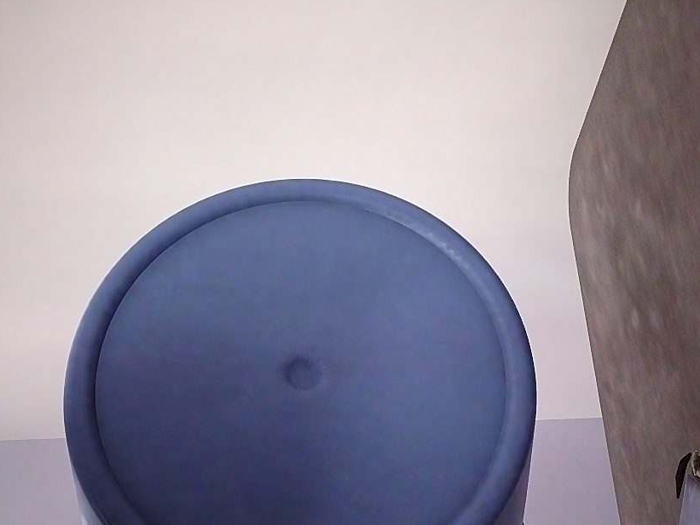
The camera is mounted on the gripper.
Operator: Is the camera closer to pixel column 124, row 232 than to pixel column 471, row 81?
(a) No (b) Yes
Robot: (a) No
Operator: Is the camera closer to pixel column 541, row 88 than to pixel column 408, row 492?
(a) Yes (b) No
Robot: (b) No
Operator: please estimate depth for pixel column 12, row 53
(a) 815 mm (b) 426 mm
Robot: (a) 815 mm
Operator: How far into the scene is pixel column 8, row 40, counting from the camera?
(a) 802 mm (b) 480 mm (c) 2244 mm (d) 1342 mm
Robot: (a) 802 mm
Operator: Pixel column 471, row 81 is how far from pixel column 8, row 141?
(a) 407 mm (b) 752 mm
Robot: (a) 407 mm
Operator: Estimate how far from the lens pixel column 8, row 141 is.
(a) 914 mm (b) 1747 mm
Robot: (a) 914 mm
